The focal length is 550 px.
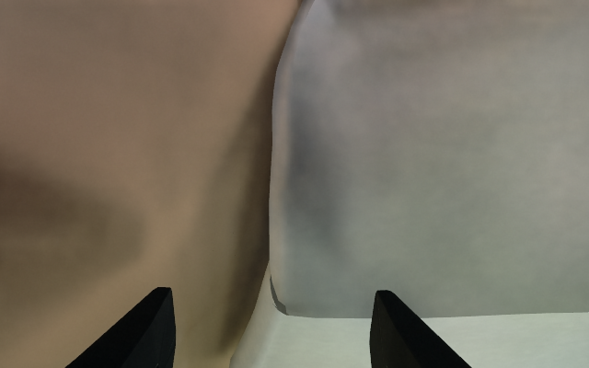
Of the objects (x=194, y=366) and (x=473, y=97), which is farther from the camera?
(x=194, y=366)

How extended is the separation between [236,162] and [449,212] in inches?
1.89

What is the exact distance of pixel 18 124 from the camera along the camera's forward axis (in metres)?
0.080

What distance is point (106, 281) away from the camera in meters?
0.116

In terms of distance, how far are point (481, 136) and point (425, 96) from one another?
0.050 ft

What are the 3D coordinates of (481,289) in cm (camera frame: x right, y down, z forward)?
(4.2, 2.4, 12.5)

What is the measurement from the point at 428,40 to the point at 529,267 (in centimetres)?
5.6

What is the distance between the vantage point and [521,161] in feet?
0.392

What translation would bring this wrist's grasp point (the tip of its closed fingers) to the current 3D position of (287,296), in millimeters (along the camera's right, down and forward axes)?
(3, -1, 13)

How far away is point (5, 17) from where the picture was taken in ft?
0.229

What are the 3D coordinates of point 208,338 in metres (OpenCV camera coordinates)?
(-0.026, 0.047, 0.168)

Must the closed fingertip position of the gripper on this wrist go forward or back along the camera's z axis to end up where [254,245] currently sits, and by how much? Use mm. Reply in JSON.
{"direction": "forward", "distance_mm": 42}

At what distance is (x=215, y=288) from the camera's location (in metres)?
0.152

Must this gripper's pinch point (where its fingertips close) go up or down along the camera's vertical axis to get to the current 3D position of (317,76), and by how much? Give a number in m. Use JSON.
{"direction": "up", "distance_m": 0.047}

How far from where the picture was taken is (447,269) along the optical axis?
0.123 metres

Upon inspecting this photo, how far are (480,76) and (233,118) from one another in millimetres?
52

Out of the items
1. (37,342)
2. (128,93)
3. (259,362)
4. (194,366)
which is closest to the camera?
(128,93)

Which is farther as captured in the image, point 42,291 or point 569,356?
point 569,356

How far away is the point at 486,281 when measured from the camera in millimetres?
125

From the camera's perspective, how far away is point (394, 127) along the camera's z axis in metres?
0.115

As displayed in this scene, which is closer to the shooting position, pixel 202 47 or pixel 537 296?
pixel 202 47

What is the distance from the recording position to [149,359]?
8.9cm

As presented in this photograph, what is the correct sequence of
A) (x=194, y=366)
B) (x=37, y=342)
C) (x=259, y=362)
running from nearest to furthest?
1. (x=37, y=342)
2. (x=259, y=362)
3. (x=194, y=366)

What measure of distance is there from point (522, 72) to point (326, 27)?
1.70 inches

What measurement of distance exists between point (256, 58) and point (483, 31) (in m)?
0.048

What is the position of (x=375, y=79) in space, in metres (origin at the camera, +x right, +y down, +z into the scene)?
(0.017, -0.021, 0.113)

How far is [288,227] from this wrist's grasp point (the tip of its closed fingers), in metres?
0.019
